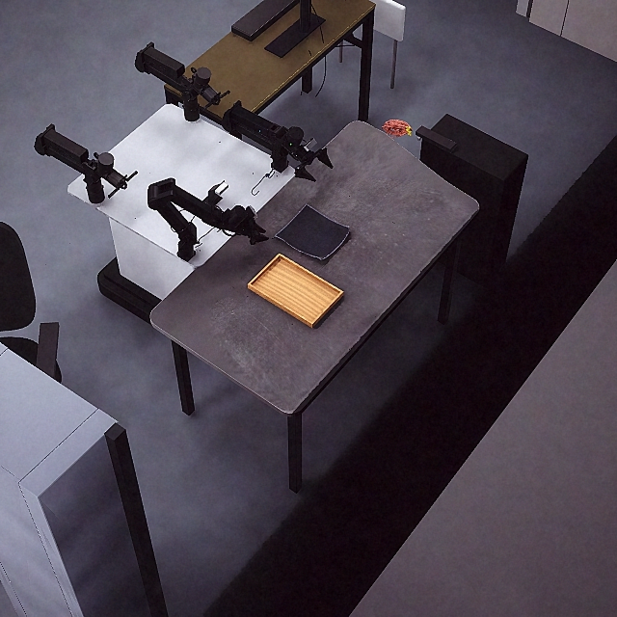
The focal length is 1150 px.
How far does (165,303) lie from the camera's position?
4.48 metres

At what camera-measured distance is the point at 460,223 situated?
15.537 feet

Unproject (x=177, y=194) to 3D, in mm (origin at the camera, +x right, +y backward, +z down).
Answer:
(-488, -4291, -427)

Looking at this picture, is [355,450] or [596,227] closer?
[355,450]

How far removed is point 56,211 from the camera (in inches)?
227.35

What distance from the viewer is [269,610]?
4.51 meters

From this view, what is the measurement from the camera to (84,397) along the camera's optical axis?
5106mm

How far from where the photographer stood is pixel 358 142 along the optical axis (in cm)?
501.9

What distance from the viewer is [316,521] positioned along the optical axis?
474.4 cm

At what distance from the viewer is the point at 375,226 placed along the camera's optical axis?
4.72 metres

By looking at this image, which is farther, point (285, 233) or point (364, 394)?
point (364, 394)

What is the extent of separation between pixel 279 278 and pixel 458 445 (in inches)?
44.22

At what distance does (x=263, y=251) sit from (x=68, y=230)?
4.810ft

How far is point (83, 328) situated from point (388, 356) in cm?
142.1

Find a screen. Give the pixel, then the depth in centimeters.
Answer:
(295, 35), 541.1 centimeters

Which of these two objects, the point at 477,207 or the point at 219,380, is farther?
the point at 219,380

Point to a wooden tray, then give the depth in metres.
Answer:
[302, 299], 4.485 metres

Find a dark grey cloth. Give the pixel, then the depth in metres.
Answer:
(316, 228), 4.707 metres

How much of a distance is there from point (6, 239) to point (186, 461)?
1.25 metres

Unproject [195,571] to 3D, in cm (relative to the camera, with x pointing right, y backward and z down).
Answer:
(-45.4, -460.9, 105.4)
